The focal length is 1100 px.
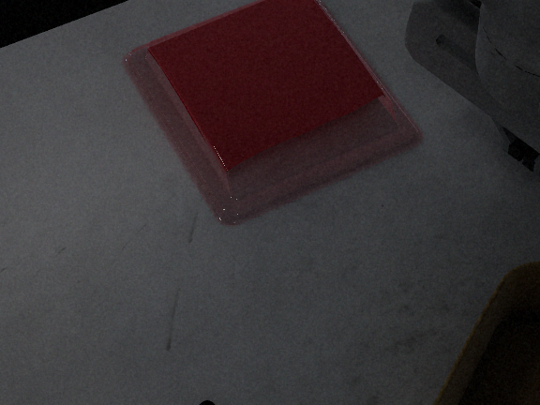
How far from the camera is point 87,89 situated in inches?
31.19

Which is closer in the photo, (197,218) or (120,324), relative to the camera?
(120,324)

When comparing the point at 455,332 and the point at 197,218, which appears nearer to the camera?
the point at 455,332

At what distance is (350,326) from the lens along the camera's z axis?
0.69 m

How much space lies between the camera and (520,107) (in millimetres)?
618

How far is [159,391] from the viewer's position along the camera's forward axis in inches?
26.07

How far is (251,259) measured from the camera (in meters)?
0.71

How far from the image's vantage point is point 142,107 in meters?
0.78

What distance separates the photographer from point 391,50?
817mm

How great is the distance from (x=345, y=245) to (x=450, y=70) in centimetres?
13.2

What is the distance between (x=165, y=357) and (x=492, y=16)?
28.2 cm

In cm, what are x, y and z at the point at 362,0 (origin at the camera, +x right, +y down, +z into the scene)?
(7.1, -15.5, 84.5)

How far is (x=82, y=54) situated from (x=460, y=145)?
0.28 meters

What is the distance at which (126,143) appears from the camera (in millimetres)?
765

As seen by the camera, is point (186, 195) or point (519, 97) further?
point (186, 195)

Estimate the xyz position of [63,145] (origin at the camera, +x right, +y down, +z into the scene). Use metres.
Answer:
(-0.143, -0.039, 0.764)

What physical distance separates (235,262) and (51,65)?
216 millimetres
